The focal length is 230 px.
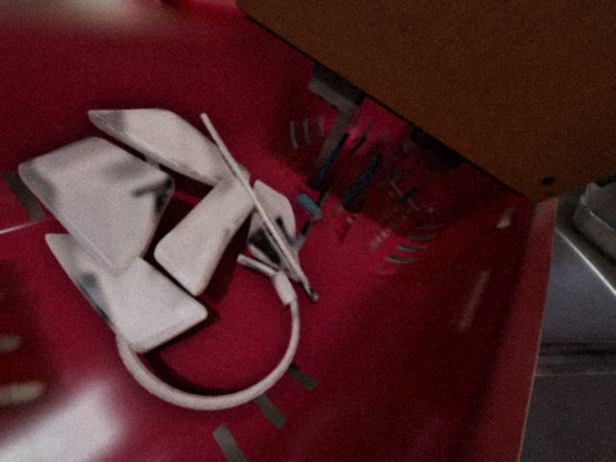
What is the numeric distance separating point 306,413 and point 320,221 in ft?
0.351

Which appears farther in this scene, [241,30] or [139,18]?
[241,30]

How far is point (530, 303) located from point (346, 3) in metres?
0.118

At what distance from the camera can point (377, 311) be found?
0.121 metres

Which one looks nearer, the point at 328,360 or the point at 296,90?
the point at 328,360

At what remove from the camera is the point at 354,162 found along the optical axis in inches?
8.62

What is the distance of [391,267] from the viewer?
158mm

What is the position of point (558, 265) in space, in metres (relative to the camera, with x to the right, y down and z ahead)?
(0.192, 0.026, 0.177)

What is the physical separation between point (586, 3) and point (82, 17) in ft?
0.521

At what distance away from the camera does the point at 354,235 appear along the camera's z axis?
168 mm

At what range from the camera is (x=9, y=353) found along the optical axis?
0.079 m

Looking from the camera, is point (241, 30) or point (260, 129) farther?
point (260, 129)

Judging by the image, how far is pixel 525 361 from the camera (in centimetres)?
6.3

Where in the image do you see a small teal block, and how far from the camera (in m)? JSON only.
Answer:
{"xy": [312, 215], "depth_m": 0.155}

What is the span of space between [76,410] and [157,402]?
0.078 ft

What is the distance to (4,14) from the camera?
0.243 ft

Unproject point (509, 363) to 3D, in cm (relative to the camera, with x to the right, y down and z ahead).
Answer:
(5.2, 3.4, 6.0)

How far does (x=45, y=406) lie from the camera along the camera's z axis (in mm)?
76
